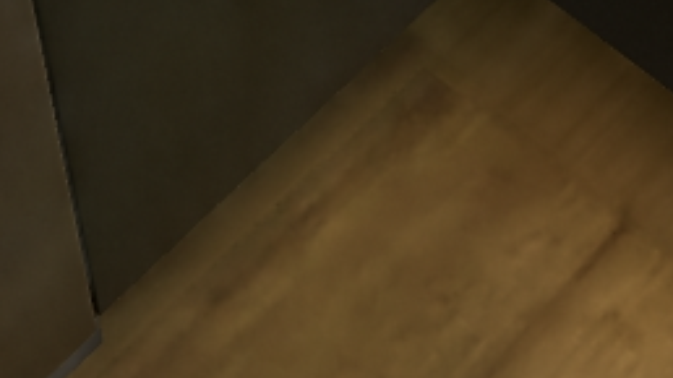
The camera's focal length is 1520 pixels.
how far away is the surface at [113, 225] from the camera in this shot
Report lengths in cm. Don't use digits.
sixty-five centimetres
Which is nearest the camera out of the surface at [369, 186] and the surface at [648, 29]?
the surface at [648, 29]
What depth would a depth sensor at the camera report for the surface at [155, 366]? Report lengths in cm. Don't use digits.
eighty-three centimetres
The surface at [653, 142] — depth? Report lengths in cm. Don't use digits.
ninety-one centimetres
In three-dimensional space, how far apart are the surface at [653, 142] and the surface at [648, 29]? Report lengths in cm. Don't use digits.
fifteen centimetres
